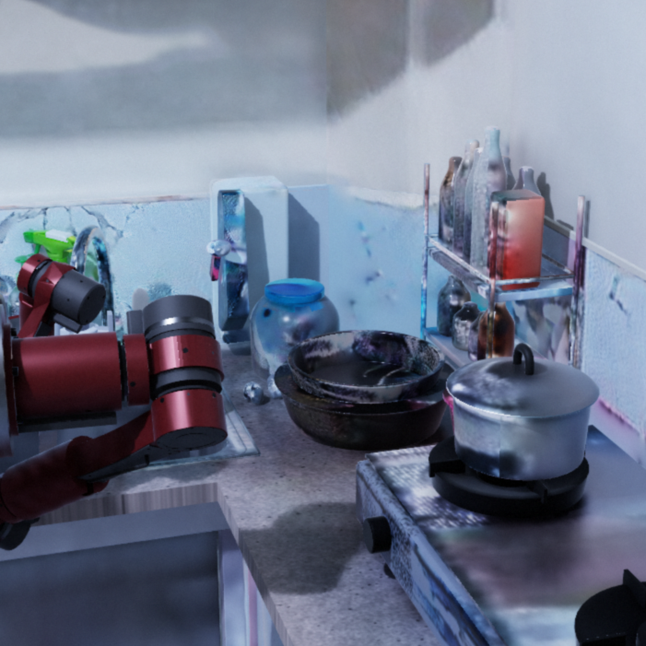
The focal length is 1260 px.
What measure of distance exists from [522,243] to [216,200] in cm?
61.3

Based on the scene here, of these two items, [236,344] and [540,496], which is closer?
[540,496]

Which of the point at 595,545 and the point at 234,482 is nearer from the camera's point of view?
the point at 595,545

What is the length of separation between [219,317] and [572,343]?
2.152 ft

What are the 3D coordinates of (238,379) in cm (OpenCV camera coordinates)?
(-15.3, 10.1, 226.8)

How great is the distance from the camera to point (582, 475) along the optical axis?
1.59 meters

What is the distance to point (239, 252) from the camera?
7.307ft

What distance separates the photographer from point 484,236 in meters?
2.02

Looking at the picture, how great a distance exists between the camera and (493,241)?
193.3cm

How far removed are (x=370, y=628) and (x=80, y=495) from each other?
1.272 feet

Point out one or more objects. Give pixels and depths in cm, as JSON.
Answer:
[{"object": "steel pot", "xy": [520, 410], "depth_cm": 150.7}, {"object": "spice rack", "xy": [549, 283], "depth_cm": 202.2}, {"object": "black pans", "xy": [393, 411], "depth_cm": 193.7}]

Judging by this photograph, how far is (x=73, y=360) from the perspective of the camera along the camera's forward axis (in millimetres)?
1421

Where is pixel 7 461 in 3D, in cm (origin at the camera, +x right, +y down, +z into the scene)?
(-56.4, 24.7, 226.0)

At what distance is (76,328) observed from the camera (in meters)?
1.63

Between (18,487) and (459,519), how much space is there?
546 millimetres

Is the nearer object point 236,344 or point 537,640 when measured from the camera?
point 537,640

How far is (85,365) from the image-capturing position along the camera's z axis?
142.2cm

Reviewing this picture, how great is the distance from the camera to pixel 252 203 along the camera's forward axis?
2269mm
